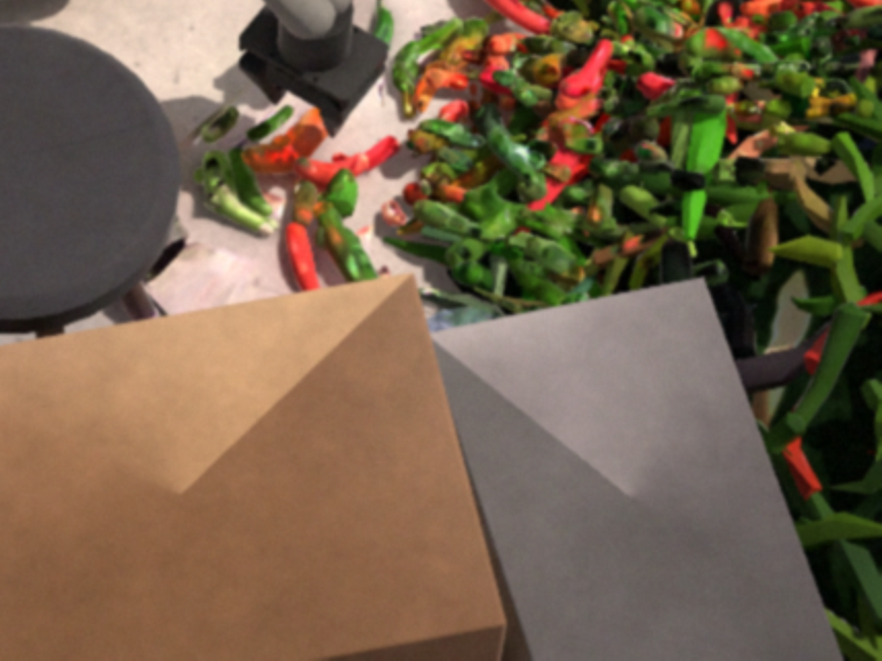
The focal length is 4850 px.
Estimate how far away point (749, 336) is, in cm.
368.1
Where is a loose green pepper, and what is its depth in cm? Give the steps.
Location: (225, 196)
Opposite edges: (202, 161), (256, 232)
Size in the image = sqrt((256 - 202)^2 + (232 - 161)^2) = 89 px
True size ≈ 7.3 cm
Distance from the camera = focal length * true size / size in the image = 4850 * 7.3 / 89 = 397.8 cm
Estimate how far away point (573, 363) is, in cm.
340.8
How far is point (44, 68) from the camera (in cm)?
347.0
